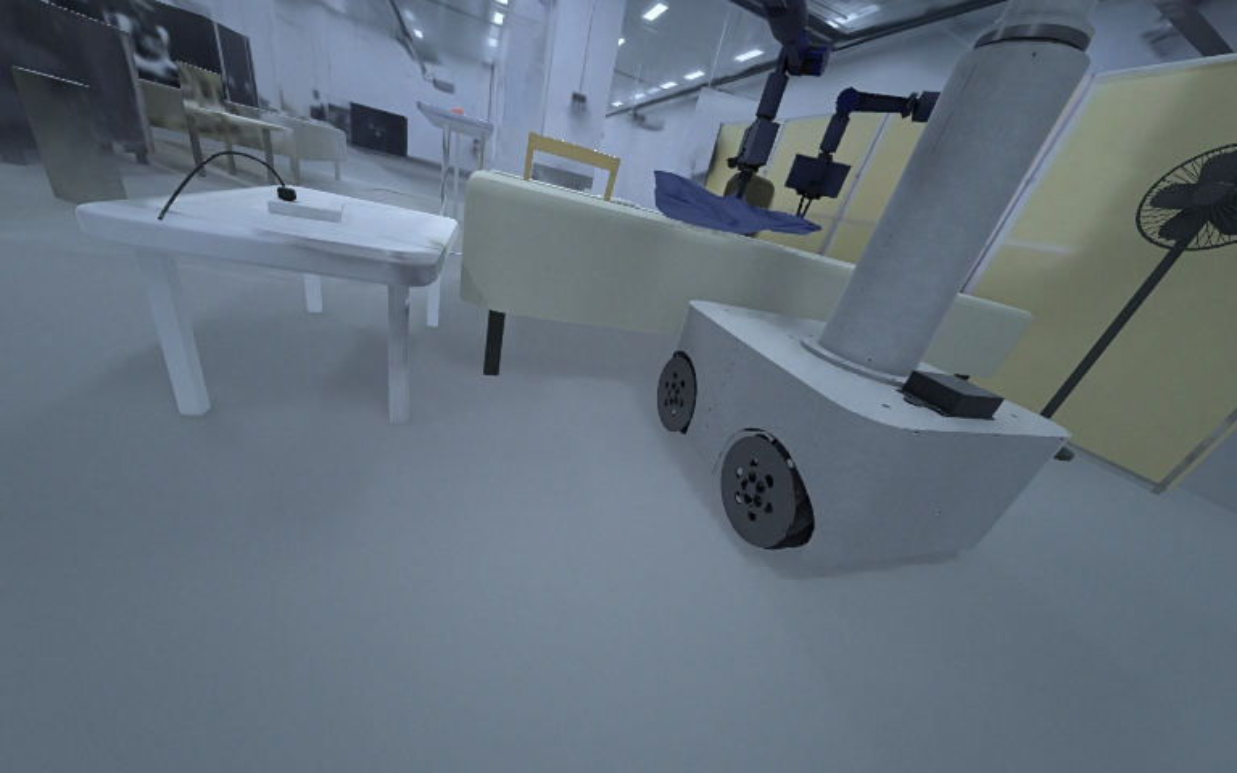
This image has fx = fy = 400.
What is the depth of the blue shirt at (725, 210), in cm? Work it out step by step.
True span ≈ 43.1 cm
Opposite edges: (653, 191), (808, 233)
Span in the image = √((808 − 653)² + (233 − 191)²) = 161 px
Distance from the camera = focal length × true span ÷ span in the image = 400 × 43.1 ÷ 161 = 107.1 cm
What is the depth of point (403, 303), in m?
0.688
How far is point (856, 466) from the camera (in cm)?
55.0
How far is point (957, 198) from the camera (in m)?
0.615
